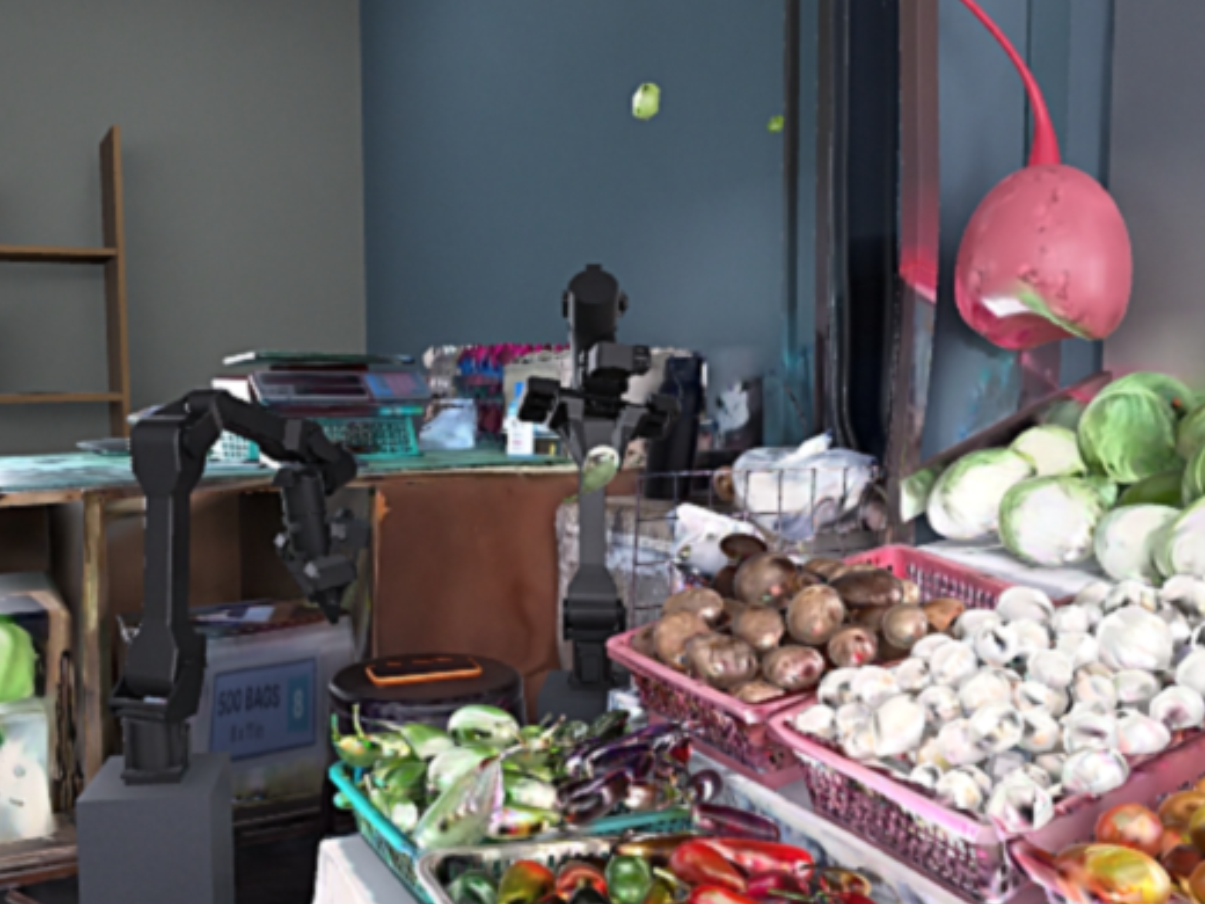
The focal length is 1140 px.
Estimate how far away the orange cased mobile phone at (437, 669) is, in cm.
173.0
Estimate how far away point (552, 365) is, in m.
2.09
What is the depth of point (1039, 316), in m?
1.50
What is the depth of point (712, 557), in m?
1.40
